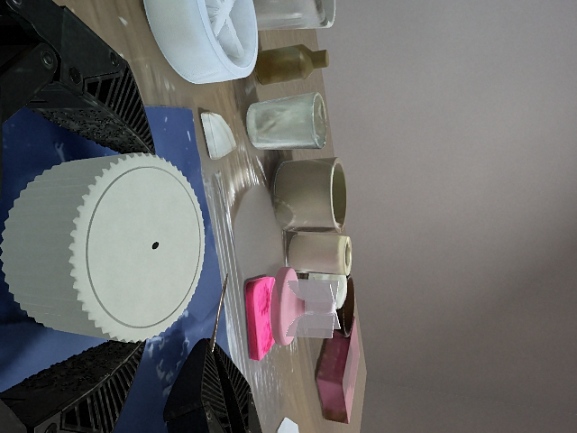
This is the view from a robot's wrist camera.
The distance from the camera to the spot at pixel (280, 69) is 36 cm.
Relative to the camera, the translucent glass container at pixel (295, 117) sits at a depth of 33 cm.
The camera's distance to the spot at pixel (110, 198) comes out to 14 cm.
The scene depth at the bright pink block at pixel (261, 291) is 37 cm.
